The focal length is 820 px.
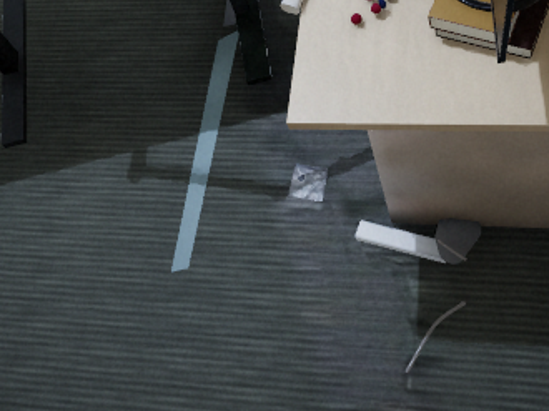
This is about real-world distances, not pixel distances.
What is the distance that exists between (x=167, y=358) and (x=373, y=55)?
1.09 metres

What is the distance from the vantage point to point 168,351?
92.19 inches

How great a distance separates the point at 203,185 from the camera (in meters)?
2.51

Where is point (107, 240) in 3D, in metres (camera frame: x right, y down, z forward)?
(-0.498, 0.099, 2.514)

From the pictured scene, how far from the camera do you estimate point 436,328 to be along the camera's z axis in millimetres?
2202

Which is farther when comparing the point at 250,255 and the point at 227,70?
the point at 227,70

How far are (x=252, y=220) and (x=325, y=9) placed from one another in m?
0.84

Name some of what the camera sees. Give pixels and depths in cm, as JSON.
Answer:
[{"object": "books", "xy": [440, 15], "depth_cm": 159.7}]

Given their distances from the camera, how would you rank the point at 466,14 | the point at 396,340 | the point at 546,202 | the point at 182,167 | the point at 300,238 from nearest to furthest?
the point at 466,14
the point at 546,202
the point at 396,340
the point at 300,238
the point at 182,167

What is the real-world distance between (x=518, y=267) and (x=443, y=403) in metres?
0.41

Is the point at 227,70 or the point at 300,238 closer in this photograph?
the point at 300,238

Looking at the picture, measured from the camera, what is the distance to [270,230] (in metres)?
2.41

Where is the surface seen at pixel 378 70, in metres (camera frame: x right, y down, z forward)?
(0.214, -0.277, 1.673)

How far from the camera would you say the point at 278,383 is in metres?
2.24

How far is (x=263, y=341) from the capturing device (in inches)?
90.25

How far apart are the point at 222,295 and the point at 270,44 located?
83.7 centimetres

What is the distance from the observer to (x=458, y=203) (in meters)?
2.15

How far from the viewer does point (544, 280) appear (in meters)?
2.18
